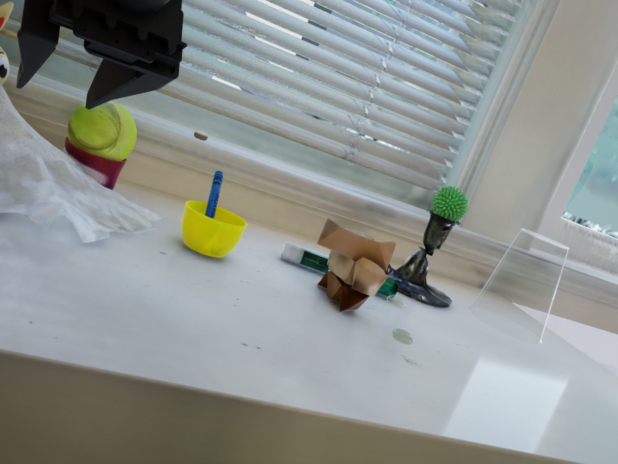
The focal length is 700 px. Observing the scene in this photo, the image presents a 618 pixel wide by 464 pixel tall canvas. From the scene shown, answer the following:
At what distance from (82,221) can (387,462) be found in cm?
27.2

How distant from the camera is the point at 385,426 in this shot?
0.407 meters

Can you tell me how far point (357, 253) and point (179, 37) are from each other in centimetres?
23.7

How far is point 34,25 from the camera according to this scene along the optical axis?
1.303 feet

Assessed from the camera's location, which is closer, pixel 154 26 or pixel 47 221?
pixel 154 26

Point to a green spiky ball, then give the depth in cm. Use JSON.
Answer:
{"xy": [451, 210], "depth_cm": 75.1}

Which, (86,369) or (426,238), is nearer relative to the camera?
(86,369)

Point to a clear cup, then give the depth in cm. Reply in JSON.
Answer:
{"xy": [537, 258], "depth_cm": 74.4}

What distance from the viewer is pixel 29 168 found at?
1.814ft

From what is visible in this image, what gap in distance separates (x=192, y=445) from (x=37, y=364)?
0.092 metres

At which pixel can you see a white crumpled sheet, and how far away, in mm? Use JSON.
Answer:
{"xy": [42, 187], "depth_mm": 539}

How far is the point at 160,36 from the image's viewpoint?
0.424 meters

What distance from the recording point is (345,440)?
0.400 m

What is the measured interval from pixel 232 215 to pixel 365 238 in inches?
4.98

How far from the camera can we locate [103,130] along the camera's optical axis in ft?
2.047

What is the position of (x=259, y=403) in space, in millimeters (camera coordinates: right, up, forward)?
(-26, -92, 375)

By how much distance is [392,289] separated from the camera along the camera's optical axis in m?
0.693

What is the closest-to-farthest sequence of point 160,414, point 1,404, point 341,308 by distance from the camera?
point 1,404, point 160,414, point 341,308

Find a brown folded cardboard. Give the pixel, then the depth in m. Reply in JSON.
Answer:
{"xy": [358, 239], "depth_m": 0.593}

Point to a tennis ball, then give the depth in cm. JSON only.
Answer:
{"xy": [100, 129], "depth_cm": 62.3}

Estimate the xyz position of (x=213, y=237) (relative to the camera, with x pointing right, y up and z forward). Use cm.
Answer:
(-8.0, -0.5, 58.8)

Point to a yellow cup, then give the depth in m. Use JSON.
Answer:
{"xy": [203, 235], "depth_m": 0.587}

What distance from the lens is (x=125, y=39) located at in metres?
0.413
